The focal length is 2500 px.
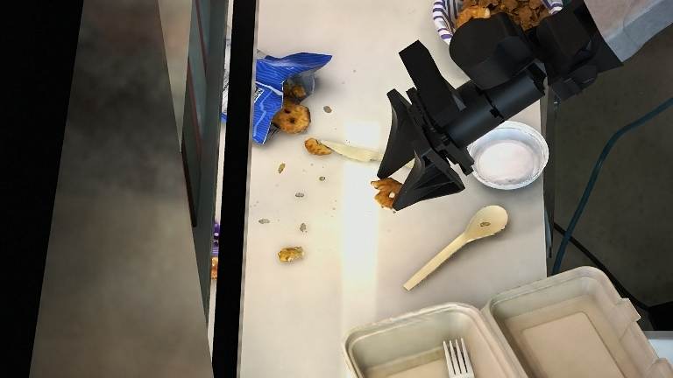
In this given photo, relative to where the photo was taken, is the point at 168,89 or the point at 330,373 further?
the point at 330,373

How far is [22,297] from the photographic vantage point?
1020 mm

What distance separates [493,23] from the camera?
8.304 feet

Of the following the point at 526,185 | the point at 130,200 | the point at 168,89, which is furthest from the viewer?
the point at 526,185

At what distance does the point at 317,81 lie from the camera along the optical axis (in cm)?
289.6

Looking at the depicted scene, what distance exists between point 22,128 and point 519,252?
168.8 centimetres

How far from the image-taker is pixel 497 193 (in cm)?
278.1

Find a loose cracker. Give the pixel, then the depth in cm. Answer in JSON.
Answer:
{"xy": [390, 185], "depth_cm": 268.3}

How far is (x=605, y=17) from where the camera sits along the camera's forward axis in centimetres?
254.8

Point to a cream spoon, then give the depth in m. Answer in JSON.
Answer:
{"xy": [481, 223], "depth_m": 2.750}

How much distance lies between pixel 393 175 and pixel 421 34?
21.4 cm

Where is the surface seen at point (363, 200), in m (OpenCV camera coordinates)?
(0.030, 0.013, 2.784)

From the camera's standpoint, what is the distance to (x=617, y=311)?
2659 millimetres

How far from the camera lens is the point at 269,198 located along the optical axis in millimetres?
2792

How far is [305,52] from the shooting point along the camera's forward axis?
2891mm

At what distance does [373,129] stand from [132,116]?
5.164 feet

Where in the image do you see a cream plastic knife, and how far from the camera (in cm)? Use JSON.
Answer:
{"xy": [375, 157], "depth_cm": 281.7}

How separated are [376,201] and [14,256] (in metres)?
1.758

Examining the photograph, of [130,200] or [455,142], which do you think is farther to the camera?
[455,142]

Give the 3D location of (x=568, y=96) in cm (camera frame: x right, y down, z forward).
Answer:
(24.0, -9.6, 258.0)
